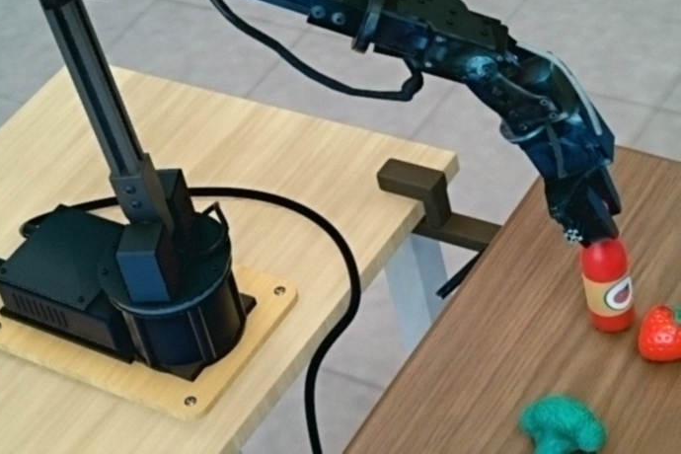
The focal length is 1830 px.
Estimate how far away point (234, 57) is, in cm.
286.0
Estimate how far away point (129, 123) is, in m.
1.25
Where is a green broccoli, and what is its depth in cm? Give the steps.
Position in the image: (578, 431)
Edges: (520, 424), (601, 424)
Span in pixels = 601 − 520 = 81 px
Physical span ≈ 5.6 cm
Depth = focal length × physical span / span in pixels = 1830 × 5.6 / 81 = 126.5 cm
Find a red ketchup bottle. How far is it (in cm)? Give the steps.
Position in the image: (611, 258)
Edges: (585, 289), (631, 281)
Span in pixels = √((631 − 585)² + (289 − 281)²) = 47 px
Physical span ≈ 3.2 cm
Depth = focal length × physical span / span in pixels = 1830 × 3.2 / 47 = 124.6 cm
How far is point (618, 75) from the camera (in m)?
2.62
